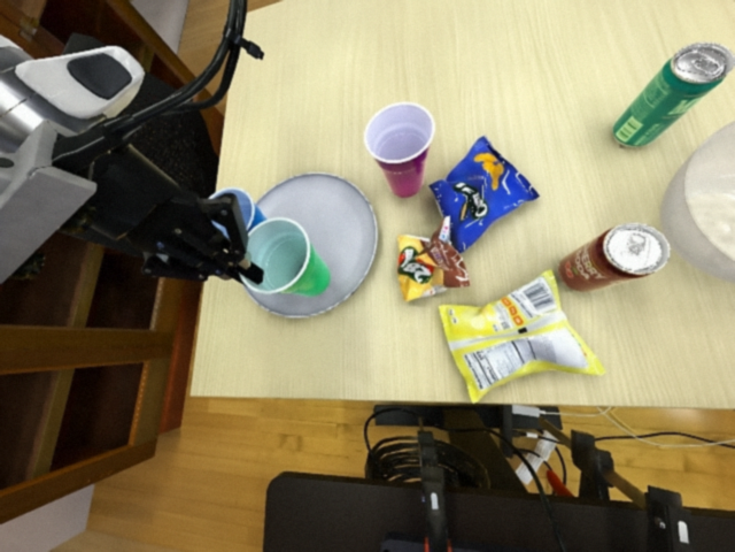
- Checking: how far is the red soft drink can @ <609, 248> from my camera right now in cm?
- approx. 26.7 cm
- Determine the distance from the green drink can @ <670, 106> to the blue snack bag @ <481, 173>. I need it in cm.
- approx. 21.6 cm
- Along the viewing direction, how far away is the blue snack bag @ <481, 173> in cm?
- approx. 36.9 cm
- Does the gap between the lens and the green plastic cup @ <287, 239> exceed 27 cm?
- yes
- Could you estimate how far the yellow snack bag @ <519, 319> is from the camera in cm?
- approx. 32.5 cm
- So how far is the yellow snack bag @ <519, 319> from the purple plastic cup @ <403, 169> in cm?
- approx. 24.4 cm
